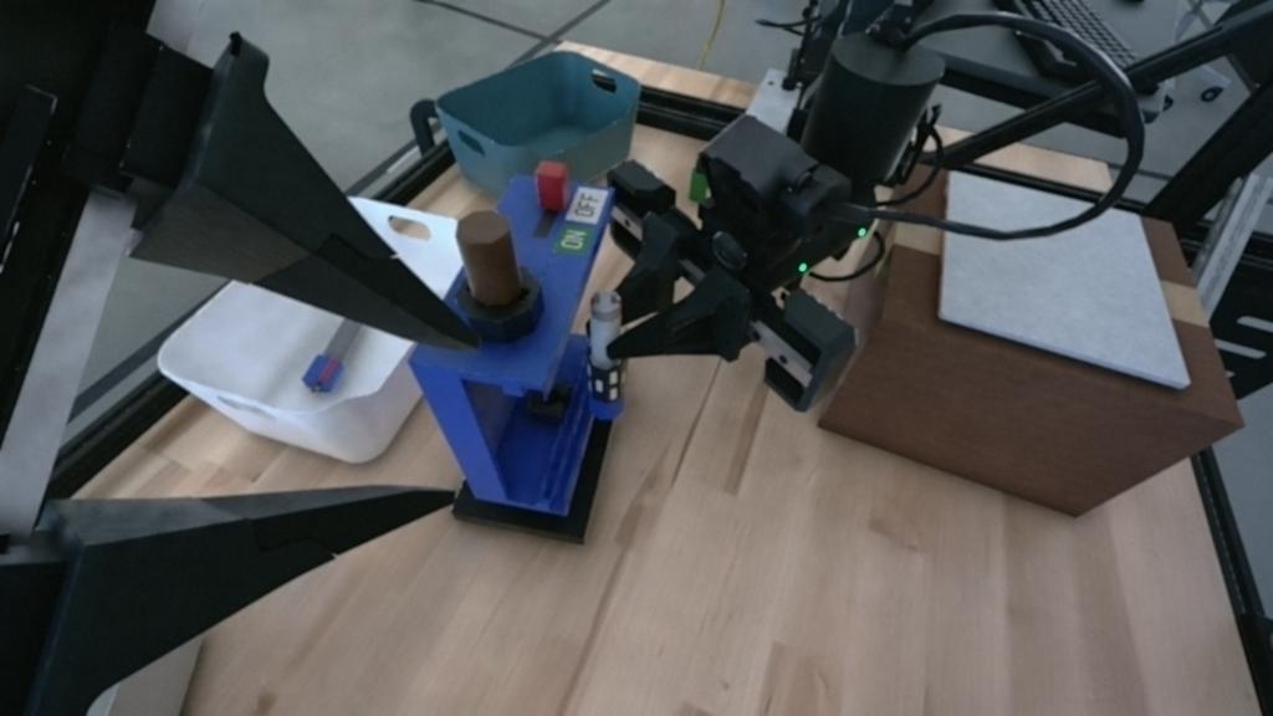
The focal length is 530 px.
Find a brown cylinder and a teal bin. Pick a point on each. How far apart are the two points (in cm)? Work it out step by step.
Brown cylinder: pixel (477, 251), depth ≈ 19.5 cm
Teal bin: pixel (526, 105), depth ≈ 61.9 cm
Offset across the image ≈ 26.8 cm
Depth offset = 61.9 − 19.5 = 42.4 cm
Straight-line distance = √(offset across the image² + depth offset²) = √(26.8² + 42.4²) = 50.2 cm
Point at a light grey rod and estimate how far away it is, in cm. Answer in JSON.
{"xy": [599, 313], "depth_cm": 26.4}
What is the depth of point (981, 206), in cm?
36.8
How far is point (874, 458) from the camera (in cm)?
39.4
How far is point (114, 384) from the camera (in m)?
1.433
